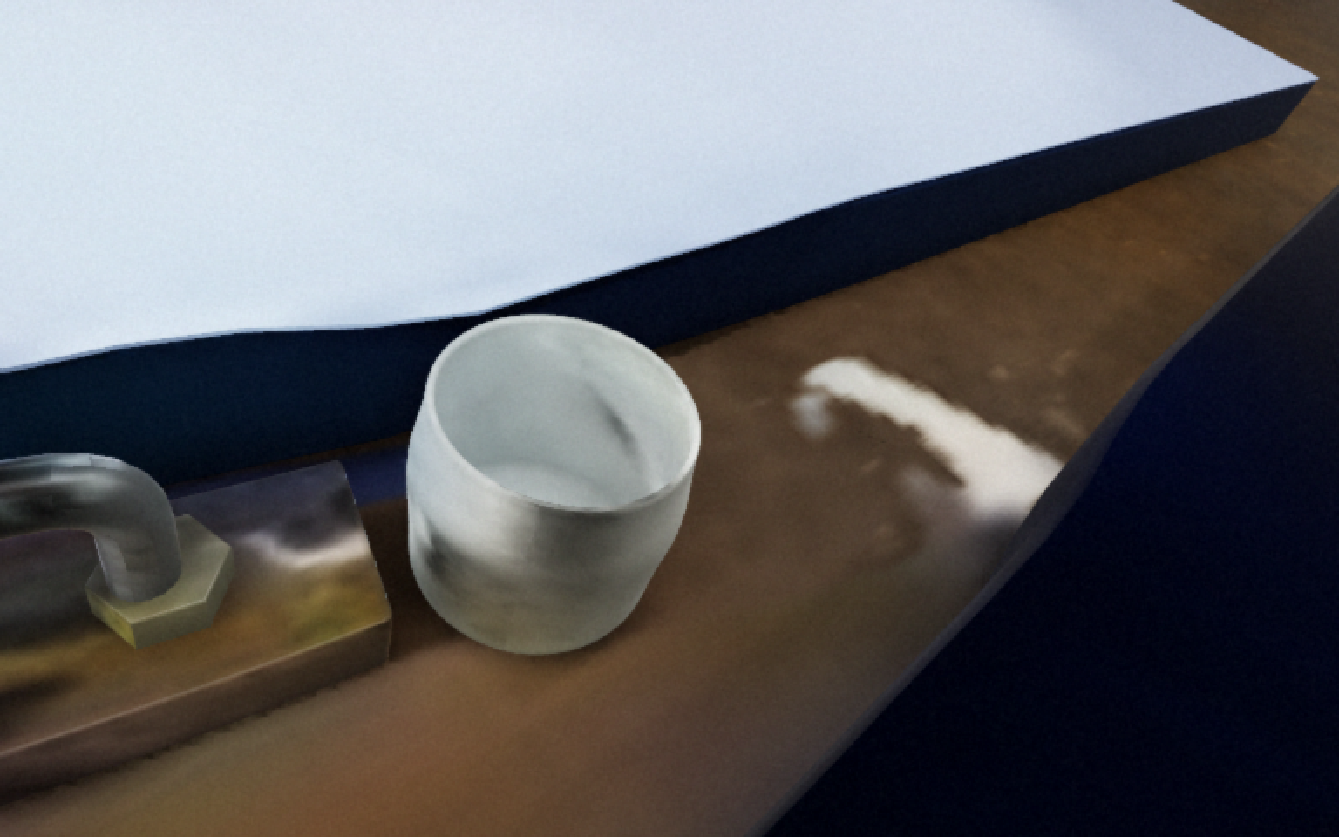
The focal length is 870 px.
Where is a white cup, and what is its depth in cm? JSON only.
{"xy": [536, 422], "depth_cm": 27.7}
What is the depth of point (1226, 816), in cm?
17.8
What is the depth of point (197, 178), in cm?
25.9
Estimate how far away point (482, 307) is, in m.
0.253
